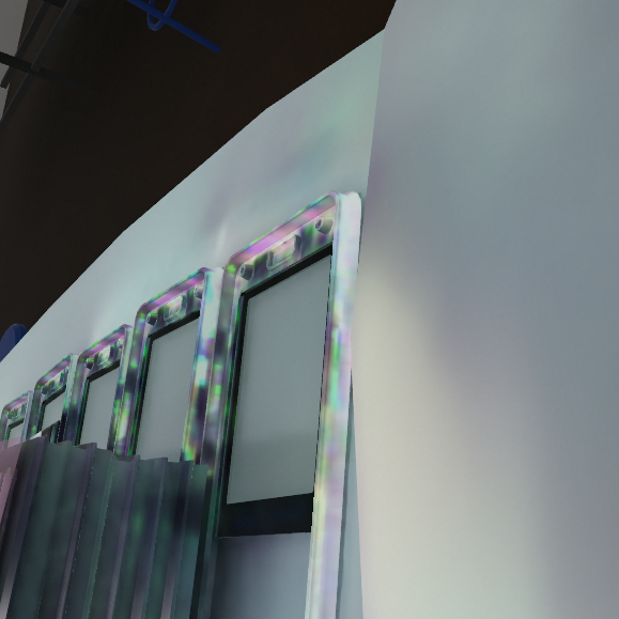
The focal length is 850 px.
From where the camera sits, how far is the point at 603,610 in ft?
0.234

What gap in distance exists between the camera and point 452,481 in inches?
3.58

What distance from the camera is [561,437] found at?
7.9 centimetres

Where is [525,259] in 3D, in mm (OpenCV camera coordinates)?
(23, -5, 89)

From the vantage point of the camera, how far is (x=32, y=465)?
16.2 centimetres

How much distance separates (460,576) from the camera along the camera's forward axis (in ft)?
0.284

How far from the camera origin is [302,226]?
7.60 inches

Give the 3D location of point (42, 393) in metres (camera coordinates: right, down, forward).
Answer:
(-0.117, 0.037, 0.372)

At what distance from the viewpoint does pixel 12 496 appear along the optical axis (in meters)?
0.166

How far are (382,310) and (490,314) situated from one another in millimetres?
22

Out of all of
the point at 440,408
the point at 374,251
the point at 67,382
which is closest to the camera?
the point at 440,408

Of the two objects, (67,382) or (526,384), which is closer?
(526,384)

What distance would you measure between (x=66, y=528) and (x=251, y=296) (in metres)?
0.072

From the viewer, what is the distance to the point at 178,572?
6.75 inches

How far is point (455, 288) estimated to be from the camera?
98 mm

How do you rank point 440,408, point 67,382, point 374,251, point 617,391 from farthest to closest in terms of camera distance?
1. point 67,382
2. point 374,251
3. point 440,408
4. point 617,391

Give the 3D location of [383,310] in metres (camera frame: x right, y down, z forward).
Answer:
(0.010, 0.000, 0.110)

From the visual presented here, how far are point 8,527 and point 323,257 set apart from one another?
8.4 cm

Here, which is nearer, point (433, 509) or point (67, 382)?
point (433, 509)

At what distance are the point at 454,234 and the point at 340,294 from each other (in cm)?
6.9

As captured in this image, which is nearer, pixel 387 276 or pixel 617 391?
pixel 617 391

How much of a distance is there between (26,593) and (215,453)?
0.059 m
